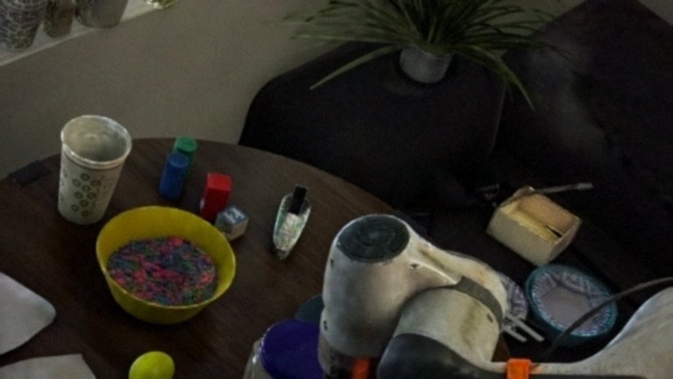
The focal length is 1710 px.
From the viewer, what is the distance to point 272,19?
126.89 inches

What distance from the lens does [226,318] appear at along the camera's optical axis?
2.174m

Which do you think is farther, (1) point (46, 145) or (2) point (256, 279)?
(1) point (46, 145)

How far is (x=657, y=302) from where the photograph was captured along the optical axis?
1.590 metres

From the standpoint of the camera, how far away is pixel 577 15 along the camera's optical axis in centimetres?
352.9

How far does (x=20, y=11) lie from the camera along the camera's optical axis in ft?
8.737

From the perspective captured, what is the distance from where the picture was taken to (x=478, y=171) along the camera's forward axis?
3543 mm

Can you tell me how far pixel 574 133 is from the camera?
3.459 meters

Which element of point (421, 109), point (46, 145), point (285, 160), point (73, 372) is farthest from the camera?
point (421, 109)

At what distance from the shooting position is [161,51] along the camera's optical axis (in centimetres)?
301.2

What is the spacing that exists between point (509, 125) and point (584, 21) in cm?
26.7

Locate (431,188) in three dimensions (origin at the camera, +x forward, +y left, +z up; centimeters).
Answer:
(346.5, -19.2, 0.3)

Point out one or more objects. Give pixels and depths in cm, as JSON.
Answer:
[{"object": "yellow bowl", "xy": [110, 239], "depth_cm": 215.9}, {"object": "green plant", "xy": [421, 41], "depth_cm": 335.5}, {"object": "open box", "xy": [506, 225], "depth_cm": 337.1}, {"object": "patterned paper cup", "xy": [97, 153], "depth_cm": 223.7}]

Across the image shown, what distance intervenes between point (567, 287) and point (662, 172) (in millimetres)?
292

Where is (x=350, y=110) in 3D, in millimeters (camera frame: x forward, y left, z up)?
(3235, -26, 150)

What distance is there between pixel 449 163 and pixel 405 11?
13.53 inches

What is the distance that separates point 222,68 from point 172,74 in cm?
14.5

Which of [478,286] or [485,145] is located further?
[485,145]
